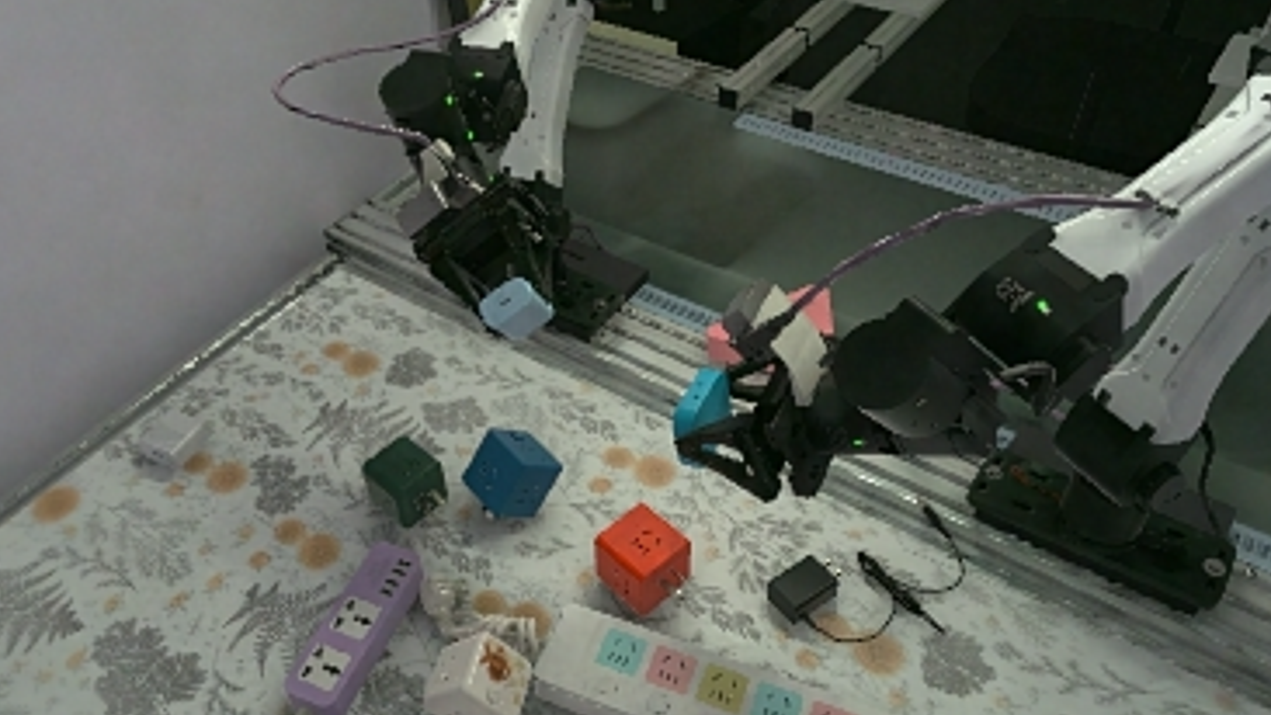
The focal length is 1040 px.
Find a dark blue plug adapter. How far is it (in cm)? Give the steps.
Position in the image: (519, 487)
Edge pixels: (486, 516), (532, 437)
Size in pixels = √((532 − 486)² + (516 − 437)²) = 91 px
Physical size ≈ 8.8 cm
Depth = focal length × physical size / size in pixels = 1040 × 8.8 / 91 = 100.6 cm
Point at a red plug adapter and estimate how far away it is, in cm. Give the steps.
Position in the image: (633, 553)
Edge pixels: (608, 527), (676, 589)
Size in pixels = √((676 − 608)² + (589 − 527)²) = 92 px
Physical size ≈ 7.6 cm
Depth = focal length × physical size / size in pixels = 1040 × 7.6 / 92 = 85.9 cm
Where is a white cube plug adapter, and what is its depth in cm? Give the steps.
Position in the image: (460, 685)
Edge pixels: (437, 658), (520, 713)
Size in pixels = √((520 − 437)² + (713 − 658)²) = 100 px
Physical size ≈ 8.0 cm
Depth = focal length × physical size / size in pixels = 1040 × 8.0 / 100 = 83.2 cm
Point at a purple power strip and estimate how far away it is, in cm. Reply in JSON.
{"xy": [317, 688], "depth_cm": 83.6}
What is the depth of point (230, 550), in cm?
98.5
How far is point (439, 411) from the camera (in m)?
1.095
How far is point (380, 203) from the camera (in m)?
1.383
